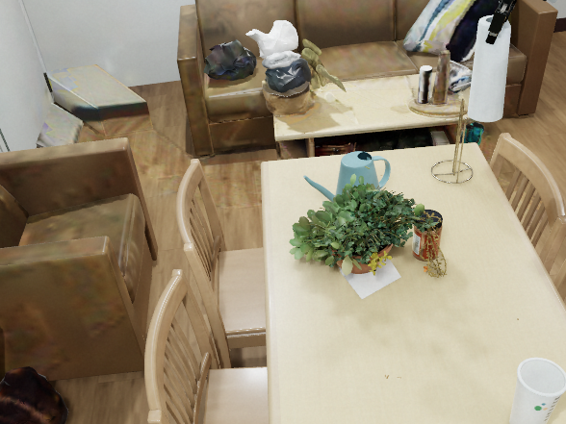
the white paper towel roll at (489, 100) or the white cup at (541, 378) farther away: white paper towel roll
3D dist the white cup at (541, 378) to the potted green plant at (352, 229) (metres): 0.56
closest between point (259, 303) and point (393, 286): point (393, 286)
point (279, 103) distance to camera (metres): 3.04
